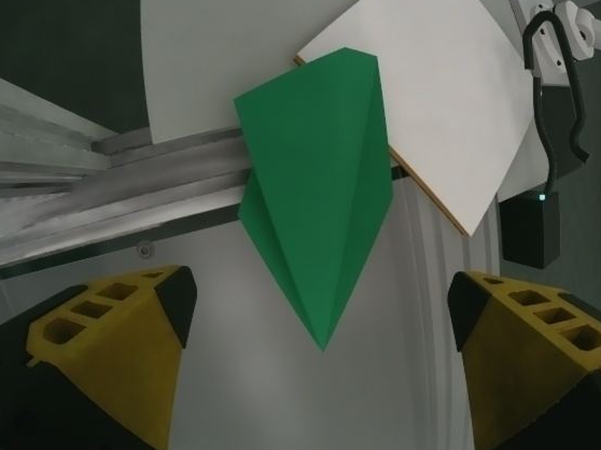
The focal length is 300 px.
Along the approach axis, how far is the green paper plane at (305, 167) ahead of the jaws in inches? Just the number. 2.8
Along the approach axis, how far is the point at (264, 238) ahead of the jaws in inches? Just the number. 3.0
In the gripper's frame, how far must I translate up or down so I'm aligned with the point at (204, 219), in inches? down: 2.5
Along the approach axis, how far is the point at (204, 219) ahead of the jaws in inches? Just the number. 5.5
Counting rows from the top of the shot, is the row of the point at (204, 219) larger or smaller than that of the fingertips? Smaller.
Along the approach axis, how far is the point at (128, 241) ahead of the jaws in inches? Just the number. 4.3
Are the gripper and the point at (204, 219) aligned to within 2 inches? No.
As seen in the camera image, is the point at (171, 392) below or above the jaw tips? Below.
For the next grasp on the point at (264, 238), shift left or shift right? left
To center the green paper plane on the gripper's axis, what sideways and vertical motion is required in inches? left: 0.3 and up: 0.5
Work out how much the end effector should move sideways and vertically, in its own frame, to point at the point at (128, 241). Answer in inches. left: 6.9 and down: 2.8
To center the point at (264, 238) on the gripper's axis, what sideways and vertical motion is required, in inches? left: 1.4 and down: 1.5
